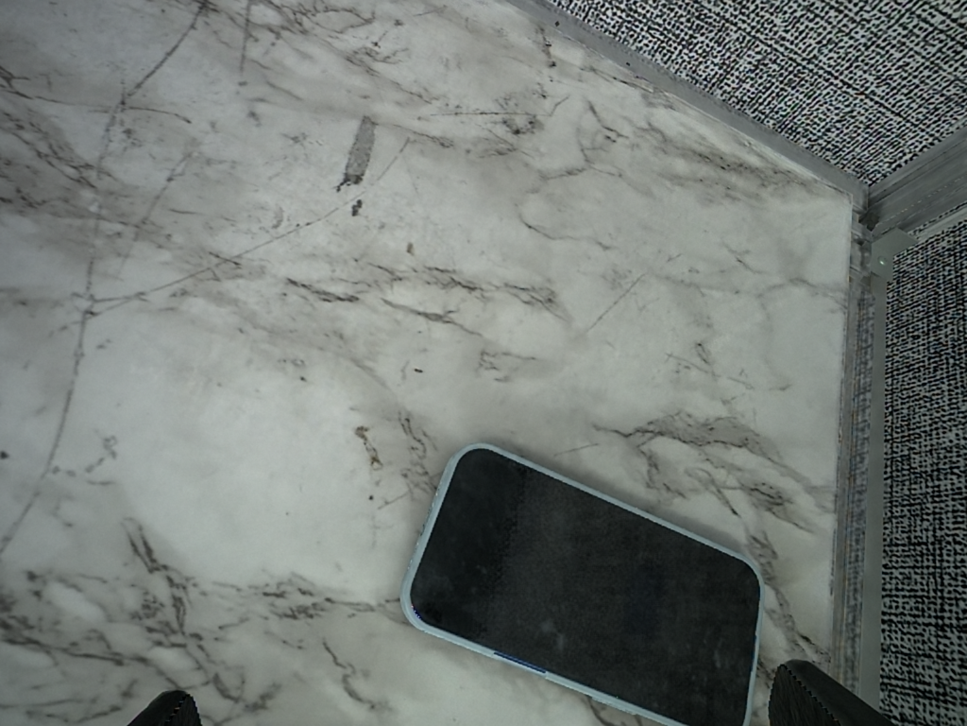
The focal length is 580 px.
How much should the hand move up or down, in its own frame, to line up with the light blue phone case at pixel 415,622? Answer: 0.081 m down
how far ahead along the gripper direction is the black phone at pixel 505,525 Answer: roughly 0.121 m
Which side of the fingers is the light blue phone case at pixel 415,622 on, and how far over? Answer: 0.023 m to the left
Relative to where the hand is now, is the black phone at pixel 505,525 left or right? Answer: right
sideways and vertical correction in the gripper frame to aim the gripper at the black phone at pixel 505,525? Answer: 0.011 m to the right and 0.063 m down
